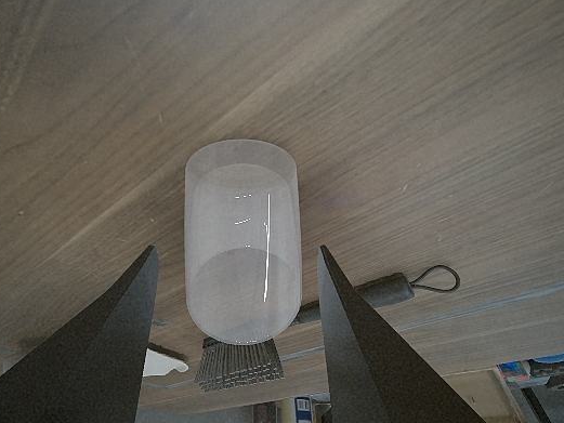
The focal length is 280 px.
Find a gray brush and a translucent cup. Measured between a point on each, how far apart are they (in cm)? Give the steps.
Gray brush: pixel (223, 366), depth ≈ 35.3 cm
Translucent cup: pixel (259, 219), depth ≈ 12.5 cm
Offset in the image plane ≈ 20.4 cm
Depth offset = 35.3 - 12.5 = 22.8 cm
Total distance = √(offset in the image plane² + depth offset²) = √(20.4² + 22.8²) = 30.6 cm
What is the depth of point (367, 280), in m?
0.28
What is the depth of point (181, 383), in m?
0.57
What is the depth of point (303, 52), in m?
0.13
